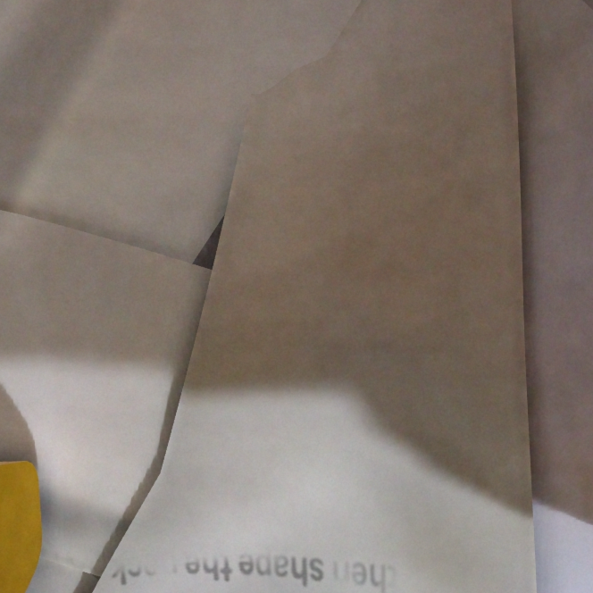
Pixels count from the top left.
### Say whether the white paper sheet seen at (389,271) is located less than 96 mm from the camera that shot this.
Yes

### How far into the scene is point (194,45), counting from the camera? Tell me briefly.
65 mm from the camera.

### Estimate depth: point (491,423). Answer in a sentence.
Point (491,423) sits about 70 mm away.

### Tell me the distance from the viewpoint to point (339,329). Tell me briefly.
Roughly 68 mm.

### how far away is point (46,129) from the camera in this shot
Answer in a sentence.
It's roughly 67 mm from the lens.

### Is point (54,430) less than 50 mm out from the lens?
No

